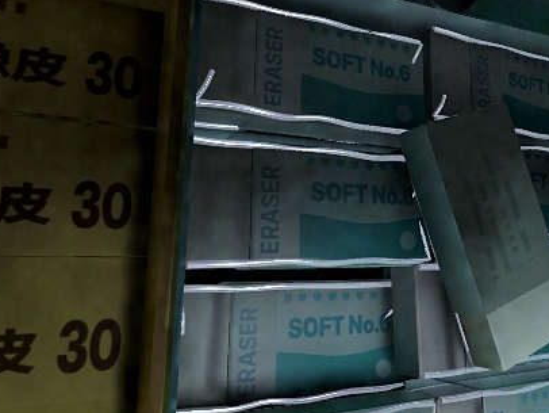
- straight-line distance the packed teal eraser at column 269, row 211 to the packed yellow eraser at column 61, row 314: 39 mm
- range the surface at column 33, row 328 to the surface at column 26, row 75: 44 mm
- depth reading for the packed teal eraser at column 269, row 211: 108 mm
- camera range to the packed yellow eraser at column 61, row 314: 106 mm
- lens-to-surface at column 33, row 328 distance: 105 mm
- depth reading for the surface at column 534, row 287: 115 mm
